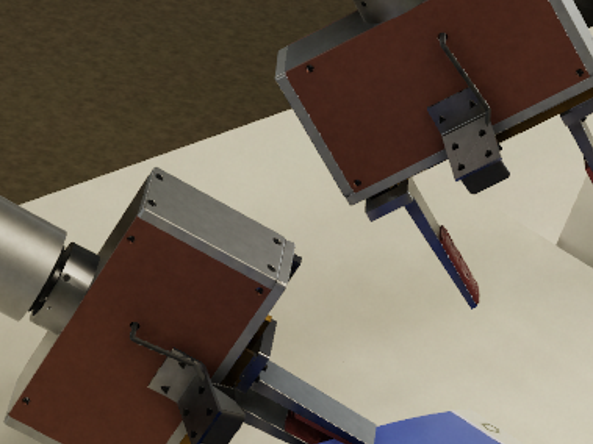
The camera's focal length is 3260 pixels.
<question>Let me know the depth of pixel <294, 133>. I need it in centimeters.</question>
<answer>Roughly 208 centimeters.</answer>
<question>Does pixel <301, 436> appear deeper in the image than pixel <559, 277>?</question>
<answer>No.</answer>
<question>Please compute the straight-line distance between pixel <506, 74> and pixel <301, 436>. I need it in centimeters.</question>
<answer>Roughly 22 centimeters.</answer>
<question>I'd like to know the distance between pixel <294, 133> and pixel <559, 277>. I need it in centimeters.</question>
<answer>Roughly 21 centimeters.</answer>
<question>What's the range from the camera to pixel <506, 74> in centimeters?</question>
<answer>Roughly 169 centimeters.</answer>
